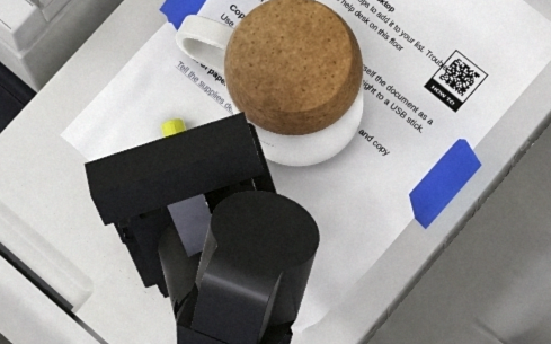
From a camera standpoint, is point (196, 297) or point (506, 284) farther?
point (506, 284)

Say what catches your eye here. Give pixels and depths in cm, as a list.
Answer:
- white mug (295, 84): 92.5 cm

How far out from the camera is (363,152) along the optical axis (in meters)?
1.032

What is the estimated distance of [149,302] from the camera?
101.6cm

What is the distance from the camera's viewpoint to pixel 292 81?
92.5 centimetres

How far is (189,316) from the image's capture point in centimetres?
79.6

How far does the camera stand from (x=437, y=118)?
1035mm

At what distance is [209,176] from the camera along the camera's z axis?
2.703ft

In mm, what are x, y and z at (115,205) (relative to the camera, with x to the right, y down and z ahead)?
(-85, 18, 823)

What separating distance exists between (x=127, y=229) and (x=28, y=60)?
7.83 inches

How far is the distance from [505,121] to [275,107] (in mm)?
191

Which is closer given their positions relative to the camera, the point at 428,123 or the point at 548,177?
the point at 428,123

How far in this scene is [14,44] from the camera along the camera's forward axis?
3.385 feet

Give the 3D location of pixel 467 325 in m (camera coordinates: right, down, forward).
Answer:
(0.135, 0.108, 1.080)

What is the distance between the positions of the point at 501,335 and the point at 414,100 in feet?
0.582

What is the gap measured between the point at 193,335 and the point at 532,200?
39.6 centimetres

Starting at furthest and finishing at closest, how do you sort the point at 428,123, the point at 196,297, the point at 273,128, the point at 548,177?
the point at 548,177 > the point at 428,123 > the point at 273,128 > the point at 196,297

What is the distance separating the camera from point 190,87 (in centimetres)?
104.8
